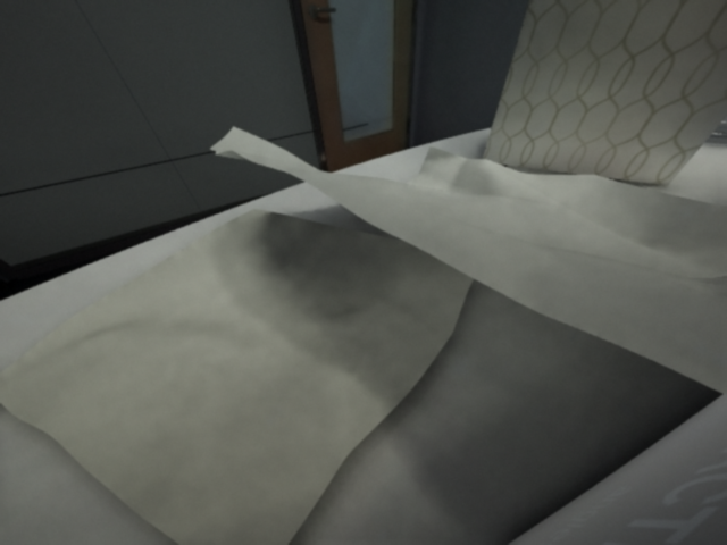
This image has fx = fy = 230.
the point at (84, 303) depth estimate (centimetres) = 10
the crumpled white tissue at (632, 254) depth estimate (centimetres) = 6
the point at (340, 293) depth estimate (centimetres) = 9
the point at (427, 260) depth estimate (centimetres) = 10
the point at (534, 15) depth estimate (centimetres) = 13
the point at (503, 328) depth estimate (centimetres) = 8
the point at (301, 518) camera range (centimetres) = 5
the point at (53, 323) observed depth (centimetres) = 9
